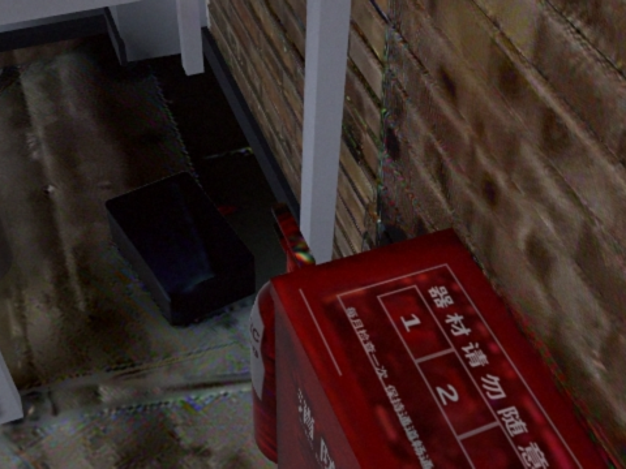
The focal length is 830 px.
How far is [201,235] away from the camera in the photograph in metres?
1.438

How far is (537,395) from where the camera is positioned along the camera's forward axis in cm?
74.9

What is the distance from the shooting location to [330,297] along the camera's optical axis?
82.2 cm

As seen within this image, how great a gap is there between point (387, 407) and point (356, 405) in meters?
0.028

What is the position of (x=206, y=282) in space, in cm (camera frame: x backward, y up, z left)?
(-137.8, -7.8, 17.5)

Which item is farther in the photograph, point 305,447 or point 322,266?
point 305,447

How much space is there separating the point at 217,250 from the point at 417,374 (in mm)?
710

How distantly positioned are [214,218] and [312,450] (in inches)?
25.90

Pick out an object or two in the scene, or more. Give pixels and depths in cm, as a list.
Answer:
- black box [157, 240]: 142.7 cm

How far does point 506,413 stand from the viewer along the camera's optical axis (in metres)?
0.735

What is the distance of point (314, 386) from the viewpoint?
78.0 centimetres

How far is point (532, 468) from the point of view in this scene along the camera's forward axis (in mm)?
700

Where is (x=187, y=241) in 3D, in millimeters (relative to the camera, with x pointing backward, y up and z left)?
(-1427, -12, 215)

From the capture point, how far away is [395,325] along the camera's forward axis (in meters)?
0.801

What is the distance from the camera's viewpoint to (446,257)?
2.833 feet

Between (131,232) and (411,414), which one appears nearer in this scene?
(411,414)

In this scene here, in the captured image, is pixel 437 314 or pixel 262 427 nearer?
pixel 437 314

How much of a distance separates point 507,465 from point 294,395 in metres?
0.269
